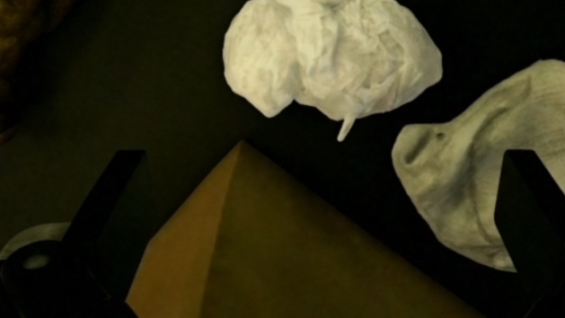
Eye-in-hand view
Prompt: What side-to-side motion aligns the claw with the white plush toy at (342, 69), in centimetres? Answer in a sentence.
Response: Lining my fingers up with the white plush toy takes a sideways move of 1.5 cm right.

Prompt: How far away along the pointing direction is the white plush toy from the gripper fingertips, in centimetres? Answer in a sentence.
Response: Ignoring sideways offset, the white plush toy is ahead of the fingertips along the tool axis by 23.6 cm.

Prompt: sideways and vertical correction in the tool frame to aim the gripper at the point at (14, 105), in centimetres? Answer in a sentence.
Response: To line the gripper up with the point at (14, 105) in its own frame, it should move 23.0 cm left and 11.8 cm down.

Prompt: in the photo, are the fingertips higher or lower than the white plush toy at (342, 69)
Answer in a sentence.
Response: The fingertips are lower in the photo.

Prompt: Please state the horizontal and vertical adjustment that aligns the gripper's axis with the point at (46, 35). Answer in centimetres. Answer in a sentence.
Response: Aligning the claw with the point at (46, 35) in the gripper frame takes 20.8 cm left and 7.3 cm down.

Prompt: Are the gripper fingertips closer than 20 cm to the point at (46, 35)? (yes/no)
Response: No

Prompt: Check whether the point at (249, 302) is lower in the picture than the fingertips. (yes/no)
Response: Yes.

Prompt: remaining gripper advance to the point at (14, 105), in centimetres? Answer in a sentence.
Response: The remaining forward travel before the fingers are even with the point at (14, 105) is 27.4 cm.

